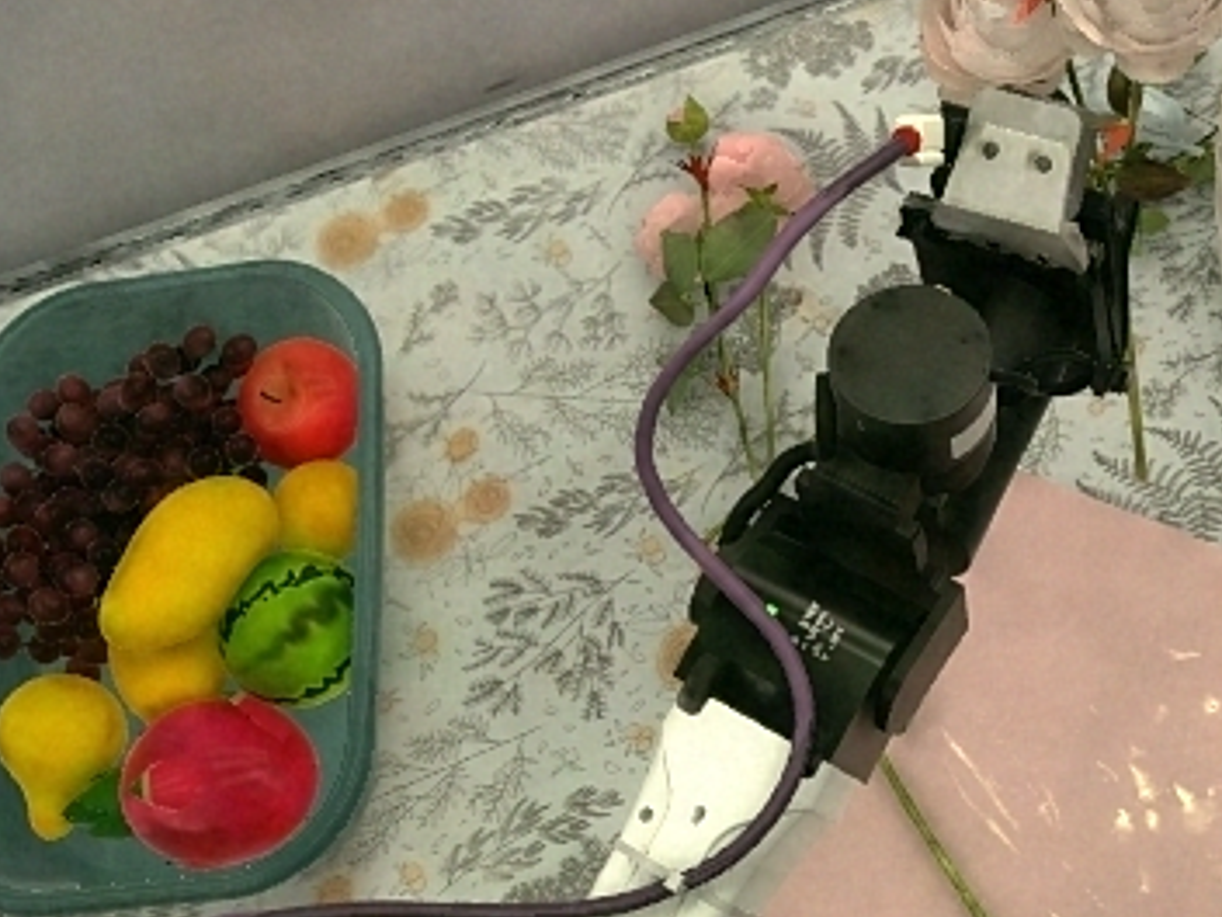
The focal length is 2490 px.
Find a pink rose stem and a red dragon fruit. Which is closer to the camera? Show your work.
Pink rose stem: pixel (730, 199), depth ≈ 145.5 cm
Red dragon fruit: pixel (234, 772), depth ≈ 131.5 cm
Depths: 131.5 < 145.5
Answer: red dragon fruit
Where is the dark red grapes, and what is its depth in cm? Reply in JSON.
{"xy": [88, 540], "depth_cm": 138.6}
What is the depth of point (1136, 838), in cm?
130.0
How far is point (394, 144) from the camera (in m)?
1.58
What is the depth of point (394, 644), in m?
1.43
